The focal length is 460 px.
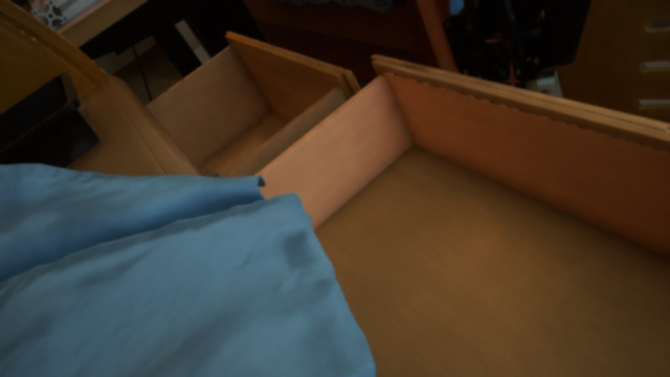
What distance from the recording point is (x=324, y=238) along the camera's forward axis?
0.416 metres

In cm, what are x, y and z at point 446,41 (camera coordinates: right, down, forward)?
(29.9, -39.5, 122.4)

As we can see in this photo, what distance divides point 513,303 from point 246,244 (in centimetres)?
18.2

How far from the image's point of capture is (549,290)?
0.291 metres

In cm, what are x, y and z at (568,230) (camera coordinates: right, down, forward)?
(16.1, 2.9, 31.4)

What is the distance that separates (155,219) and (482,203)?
9.61 inches

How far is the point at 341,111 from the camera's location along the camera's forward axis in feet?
1.312

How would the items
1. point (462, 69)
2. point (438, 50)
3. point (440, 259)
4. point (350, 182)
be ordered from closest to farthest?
point (440, 259)
point (462, 69)
point (350, 182)
point (438, 50)

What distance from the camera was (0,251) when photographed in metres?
0.256

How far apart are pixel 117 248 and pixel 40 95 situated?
1.352 ft

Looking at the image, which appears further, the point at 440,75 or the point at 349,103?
the point at 349,103

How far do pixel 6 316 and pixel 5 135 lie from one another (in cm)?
41.5

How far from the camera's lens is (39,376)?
182 mm

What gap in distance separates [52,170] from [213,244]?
17.4cm

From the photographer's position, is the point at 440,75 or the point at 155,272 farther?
the point at 440,75

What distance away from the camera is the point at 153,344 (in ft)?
0.585

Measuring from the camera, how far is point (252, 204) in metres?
0.252

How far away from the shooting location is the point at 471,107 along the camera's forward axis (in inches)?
13.08

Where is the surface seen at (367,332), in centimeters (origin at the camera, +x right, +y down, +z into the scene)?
(2.4, 10.3, 32.7)

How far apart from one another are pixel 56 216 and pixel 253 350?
18.6 cm

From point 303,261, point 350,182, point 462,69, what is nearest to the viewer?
point 303,261

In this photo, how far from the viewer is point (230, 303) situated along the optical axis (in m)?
0.183

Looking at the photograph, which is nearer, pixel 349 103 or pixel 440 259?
pixel 440 259
